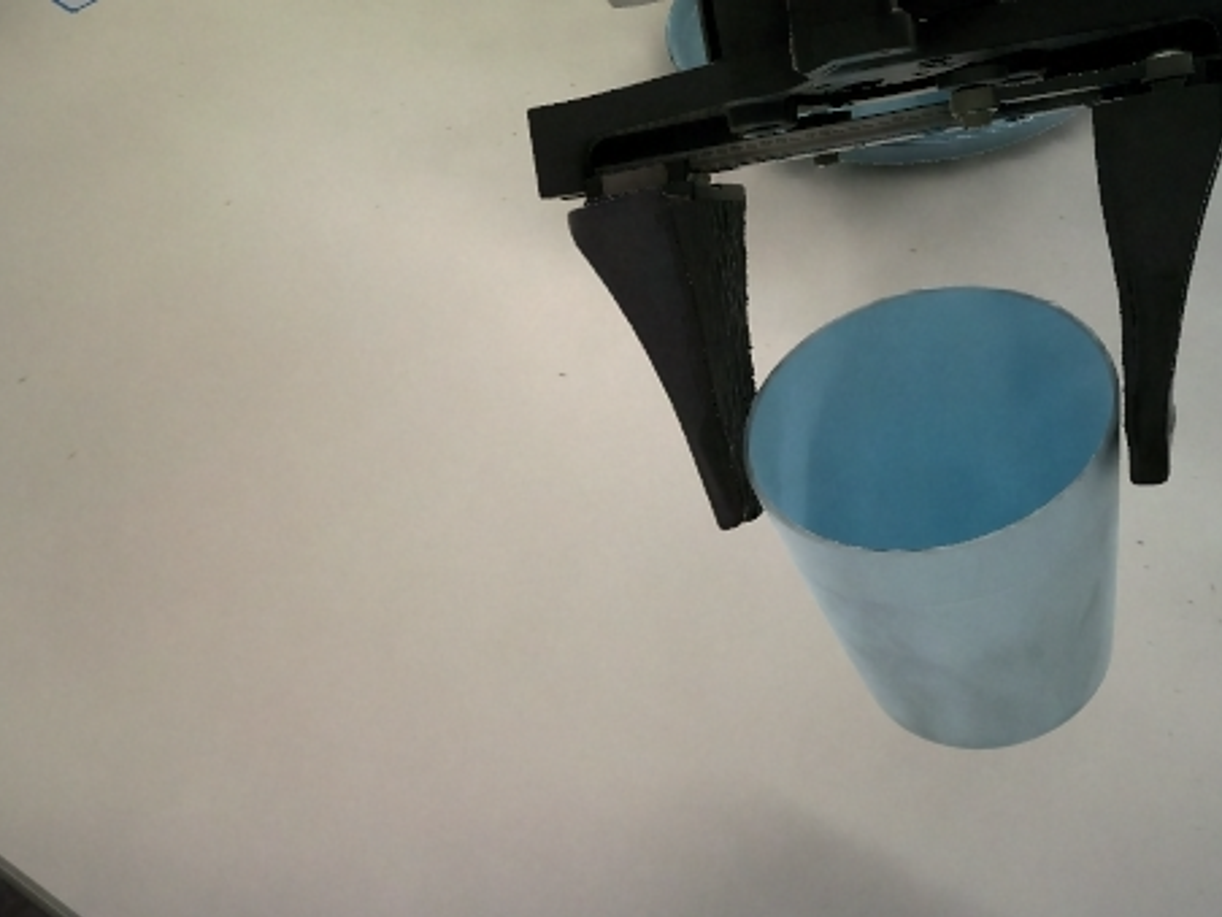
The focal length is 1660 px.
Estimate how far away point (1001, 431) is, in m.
0.37
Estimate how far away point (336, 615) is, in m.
0.49
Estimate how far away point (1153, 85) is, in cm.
29.1
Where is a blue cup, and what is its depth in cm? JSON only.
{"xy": [1001, 490], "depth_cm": 38.4}
